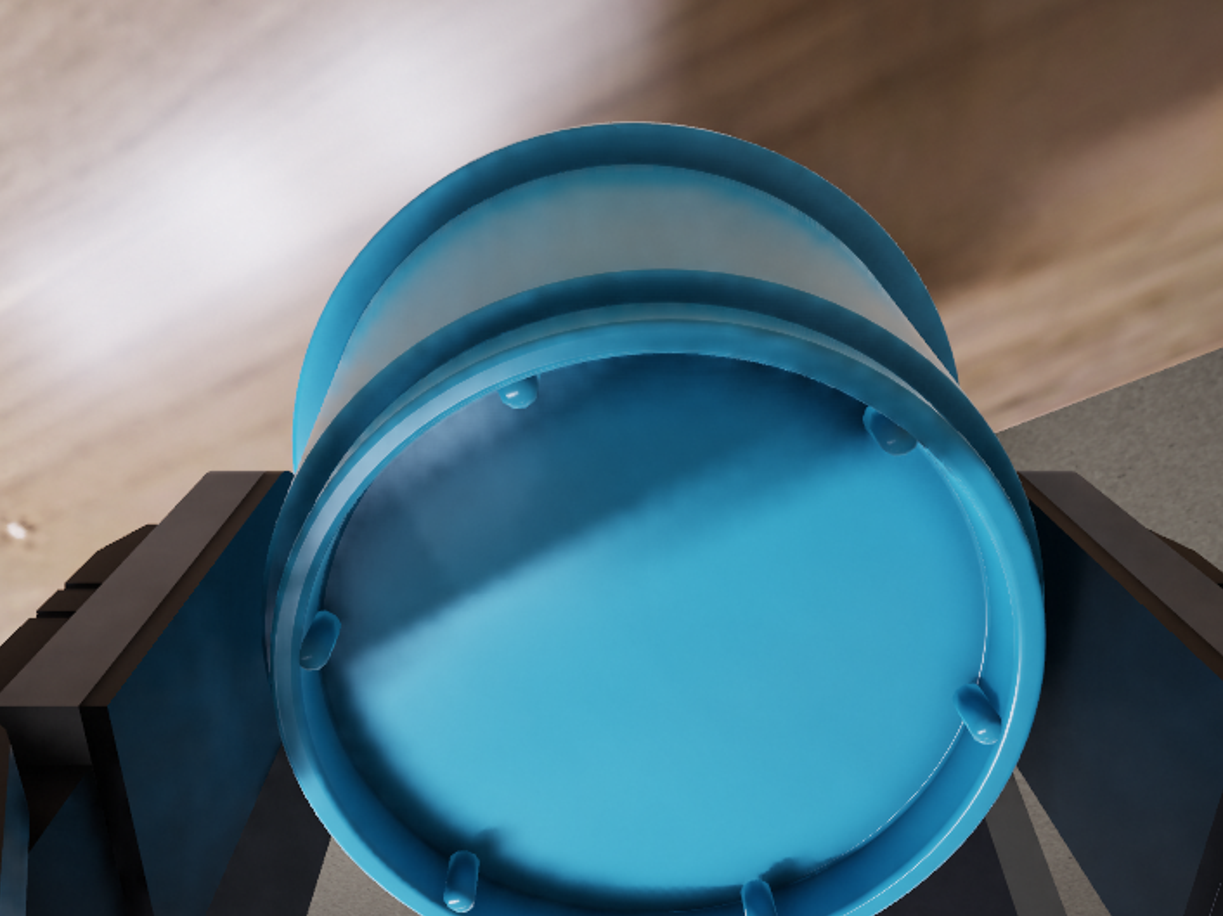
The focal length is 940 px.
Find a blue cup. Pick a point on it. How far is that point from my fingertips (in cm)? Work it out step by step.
Where the fingertips would meet: at (637, 569), depth ≈ 8.9 cm
Blue cup: at (586, 513), depth ≈ 6.8 cm
Ahead = object depth − fingertip depth = 6.8 − 8.9 = -2.1 cm
Right of the fingertips ≈ -0.5 cm
Down from the fingertips ≈ -0.7 cm
Distance = √(ahead² + right² + down²) = √((-2.1)² + (-0.5)² + (-0.7)²) = 2.3 cm
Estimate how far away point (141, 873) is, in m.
0.057
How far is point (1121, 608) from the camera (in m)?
0.064
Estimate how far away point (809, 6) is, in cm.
13.7
